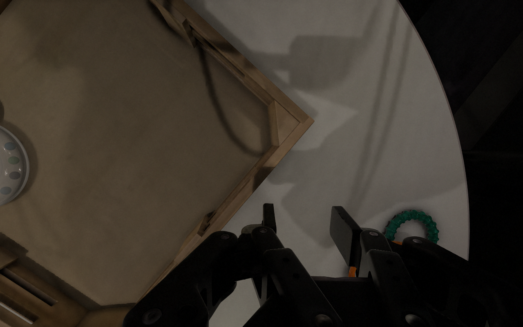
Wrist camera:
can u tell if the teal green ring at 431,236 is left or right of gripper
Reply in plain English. Compared with the jaws, the teal green ring at 431,236 is off to the right.
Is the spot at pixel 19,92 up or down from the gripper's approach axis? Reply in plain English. To aim directly at the spot at pixel 19,92, the end effector must shift, in its own frame, up.
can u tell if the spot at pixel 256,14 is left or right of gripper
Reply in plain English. Compared with the jaws, the spot at pixel 256,14 is off to the left.
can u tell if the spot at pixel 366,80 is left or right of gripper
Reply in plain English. Compared with the jaws, the spot at pixel 366,80 is off to the right.
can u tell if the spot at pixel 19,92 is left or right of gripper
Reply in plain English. Compared with the jaws, the spot at pixel 19,92 is off to the left.
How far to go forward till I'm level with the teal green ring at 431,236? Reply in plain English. Looking down the gripper's axis, the fingertips are behind the teal green ring at 431,236 by 9.4 cm.
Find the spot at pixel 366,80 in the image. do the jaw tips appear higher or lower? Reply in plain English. The jaw tips are lower in the image.
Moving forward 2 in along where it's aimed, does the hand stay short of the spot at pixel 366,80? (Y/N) Y.
